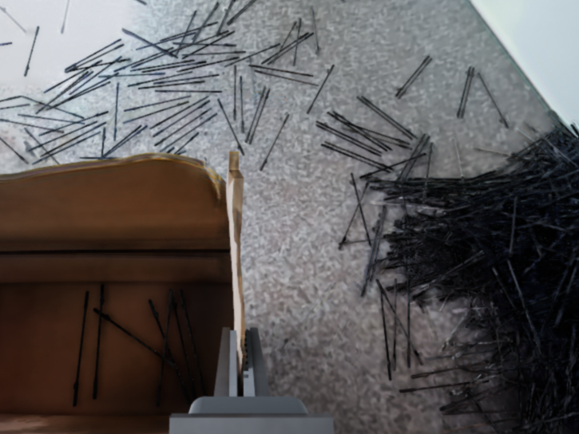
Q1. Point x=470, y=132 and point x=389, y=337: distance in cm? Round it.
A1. 37

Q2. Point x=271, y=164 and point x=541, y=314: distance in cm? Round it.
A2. 41

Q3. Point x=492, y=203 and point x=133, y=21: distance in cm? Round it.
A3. 69

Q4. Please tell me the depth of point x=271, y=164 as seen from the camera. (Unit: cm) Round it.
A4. 61

